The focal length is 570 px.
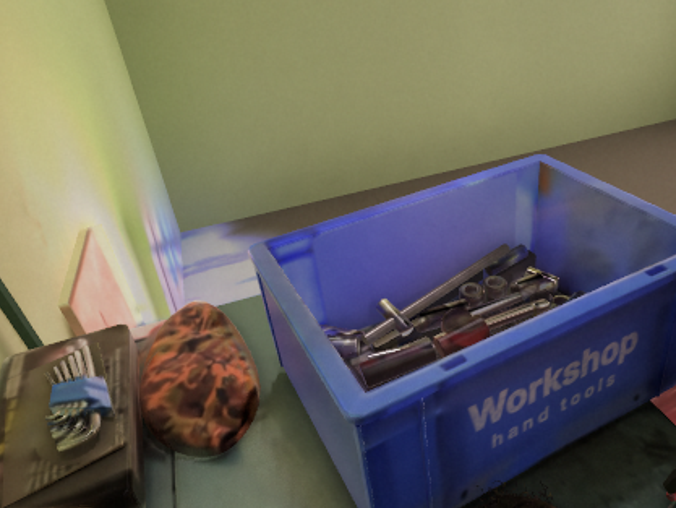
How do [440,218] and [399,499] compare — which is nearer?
[399,499]

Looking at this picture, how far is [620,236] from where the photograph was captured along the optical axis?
1.896ft

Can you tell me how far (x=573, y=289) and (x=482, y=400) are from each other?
317 mm

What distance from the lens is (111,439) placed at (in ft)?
1.838

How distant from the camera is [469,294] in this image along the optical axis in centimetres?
66.4

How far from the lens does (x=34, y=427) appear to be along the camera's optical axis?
0.589 metres

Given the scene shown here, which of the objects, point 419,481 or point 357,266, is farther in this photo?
point 357,266

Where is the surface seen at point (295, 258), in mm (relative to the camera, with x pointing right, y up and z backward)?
(-41, -5, -595)

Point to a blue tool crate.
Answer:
[548,372]

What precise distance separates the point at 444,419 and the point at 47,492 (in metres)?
0.349

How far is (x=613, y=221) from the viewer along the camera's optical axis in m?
0.580

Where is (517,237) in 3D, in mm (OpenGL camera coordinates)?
(229, 20, -708)

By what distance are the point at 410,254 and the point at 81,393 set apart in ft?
1.196

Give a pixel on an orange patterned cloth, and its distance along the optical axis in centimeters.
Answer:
(208, 377), 63.3 centimeters

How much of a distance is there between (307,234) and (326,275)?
0.178ft

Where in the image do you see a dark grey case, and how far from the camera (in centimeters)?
[124,482], 51.8 centimeters

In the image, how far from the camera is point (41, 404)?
616 millimetres

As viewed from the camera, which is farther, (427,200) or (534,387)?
(427,200)

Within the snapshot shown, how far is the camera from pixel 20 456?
1.838ft

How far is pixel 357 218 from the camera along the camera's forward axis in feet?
1.986
